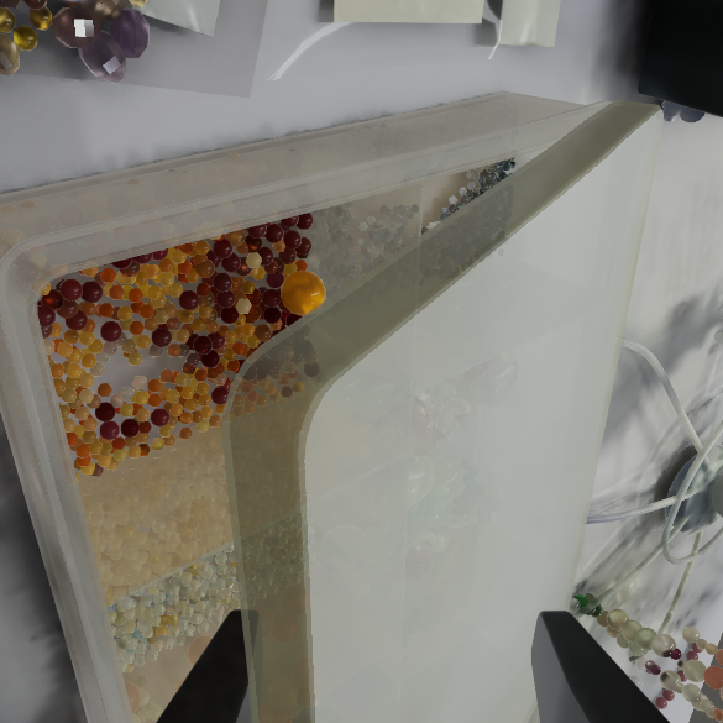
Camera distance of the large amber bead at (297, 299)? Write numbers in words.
one hundred fifty-eight millimetres

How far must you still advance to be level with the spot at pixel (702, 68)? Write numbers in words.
one hundred thirty-seven millimetres

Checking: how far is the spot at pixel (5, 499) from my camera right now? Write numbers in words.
one hundred fifty-two millimetres

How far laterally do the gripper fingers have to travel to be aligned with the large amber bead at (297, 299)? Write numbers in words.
seventeen millimetres to the left

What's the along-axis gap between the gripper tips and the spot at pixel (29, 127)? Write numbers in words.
forty-nine millimetres

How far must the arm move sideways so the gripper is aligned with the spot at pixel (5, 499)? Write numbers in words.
seventy-one millimetres to the left

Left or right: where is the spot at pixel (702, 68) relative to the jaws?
right

